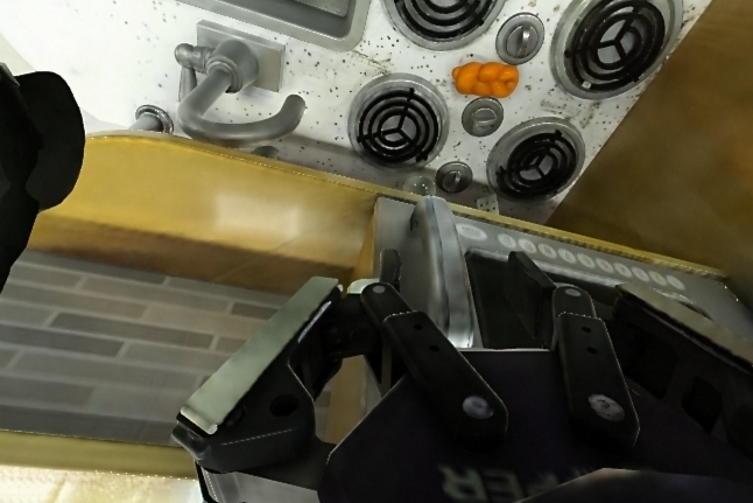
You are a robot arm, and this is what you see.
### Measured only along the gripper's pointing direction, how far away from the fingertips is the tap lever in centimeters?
26.2

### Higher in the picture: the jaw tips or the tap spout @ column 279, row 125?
the tap spout @ column 279, row 125

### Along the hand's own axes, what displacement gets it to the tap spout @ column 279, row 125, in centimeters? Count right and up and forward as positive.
[-11.9, 5.3, 15.3]

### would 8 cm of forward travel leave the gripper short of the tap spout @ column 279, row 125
yes

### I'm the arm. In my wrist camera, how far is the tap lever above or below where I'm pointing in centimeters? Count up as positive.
11.7

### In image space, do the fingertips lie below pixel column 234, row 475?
no

